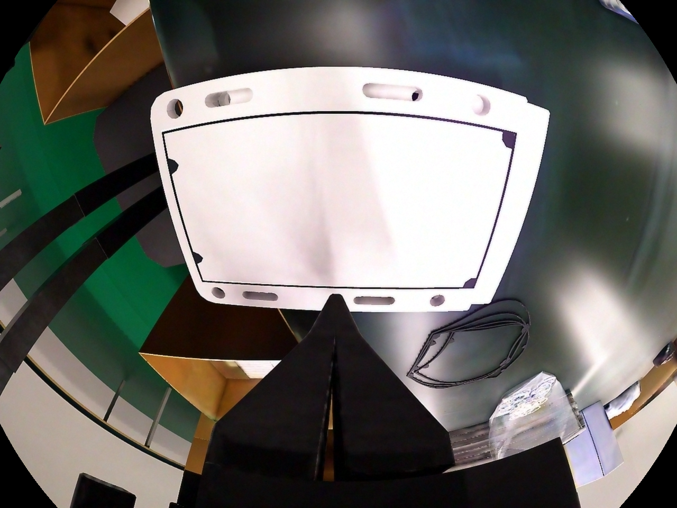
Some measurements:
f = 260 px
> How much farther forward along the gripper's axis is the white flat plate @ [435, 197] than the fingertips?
0.9cm.
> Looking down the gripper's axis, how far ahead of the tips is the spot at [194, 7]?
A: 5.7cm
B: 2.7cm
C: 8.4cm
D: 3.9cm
A
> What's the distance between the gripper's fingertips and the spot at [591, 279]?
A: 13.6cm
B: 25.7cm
B
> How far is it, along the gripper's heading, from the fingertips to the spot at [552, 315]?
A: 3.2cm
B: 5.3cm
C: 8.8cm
B
